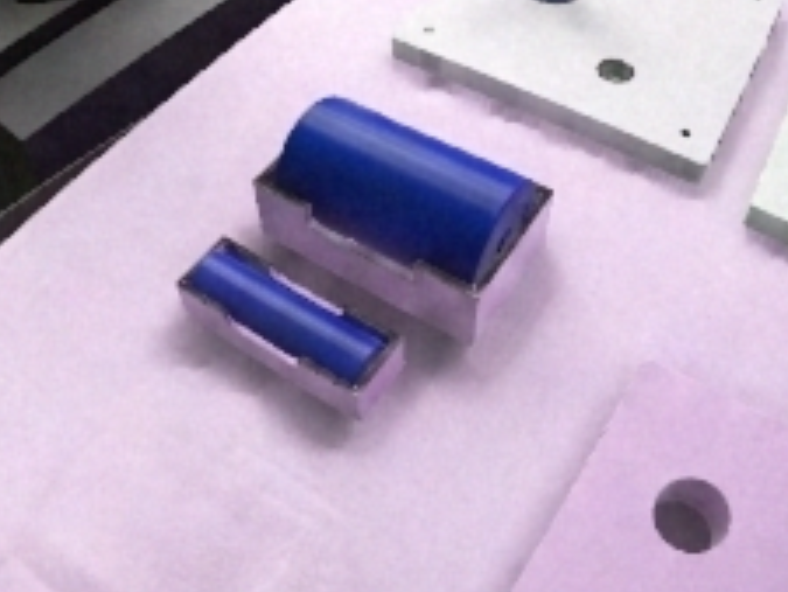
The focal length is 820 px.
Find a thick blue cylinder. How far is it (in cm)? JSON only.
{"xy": [443, 208], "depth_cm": 18.7}
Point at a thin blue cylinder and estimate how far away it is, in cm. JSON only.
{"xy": [257, 317], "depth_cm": 18.7}
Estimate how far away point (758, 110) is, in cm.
25.7
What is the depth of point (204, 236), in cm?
22.0
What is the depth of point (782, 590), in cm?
14.0
